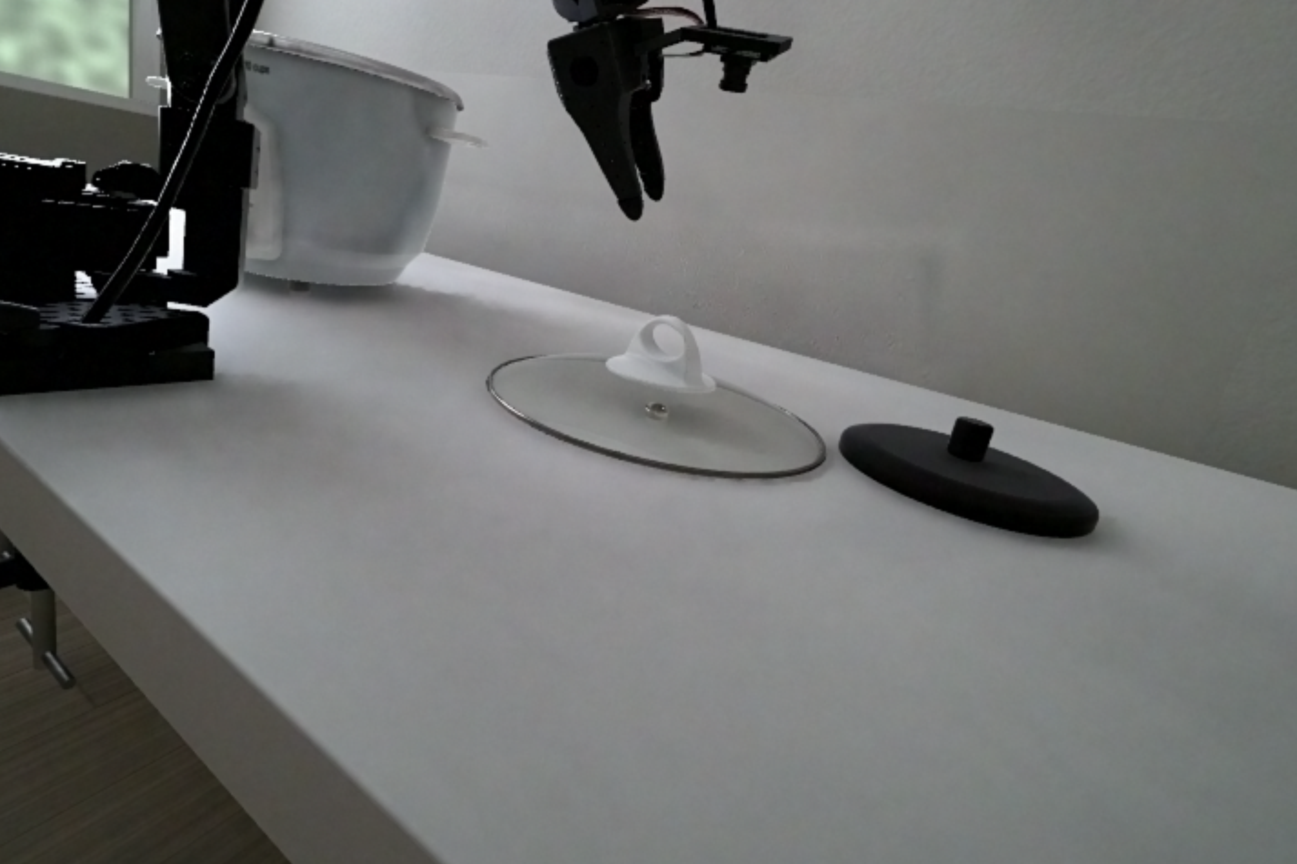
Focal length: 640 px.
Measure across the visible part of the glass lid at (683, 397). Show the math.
Actual span ≈ 17.8 cm
Endpoints: (524, 357), (814, 430)
Apparent span = √((814 - 524)² + (430 - 357)²) = 299 px
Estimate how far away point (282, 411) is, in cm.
26.8
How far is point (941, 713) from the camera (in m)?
0.159
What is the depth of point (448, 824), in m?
0.109
